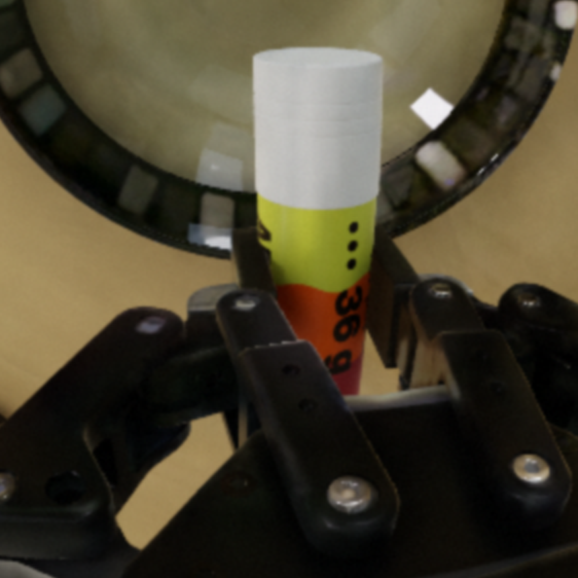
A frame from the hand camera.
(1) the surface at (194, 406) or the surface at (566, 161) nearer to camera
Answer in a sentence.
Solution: The surface at (194, 406) is the nearer one.
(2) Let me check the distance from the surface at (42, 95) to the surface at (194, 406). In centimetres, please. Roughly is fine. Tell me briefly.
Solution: Just about 12 cm.
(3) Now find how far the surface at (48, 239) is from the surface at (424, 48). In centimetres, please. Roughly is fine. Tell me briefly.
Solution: 17 cm or so.
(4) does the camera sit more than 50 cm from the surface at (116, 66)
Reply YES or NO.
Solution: NO
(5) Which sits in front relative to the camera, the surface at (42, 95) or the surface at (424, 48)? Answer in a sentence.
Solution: The surface at (42, 95) sits closer.
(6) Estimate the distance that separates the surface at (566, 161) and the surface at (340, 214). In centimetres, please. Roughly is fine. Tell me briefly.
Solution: roughly 19 cm
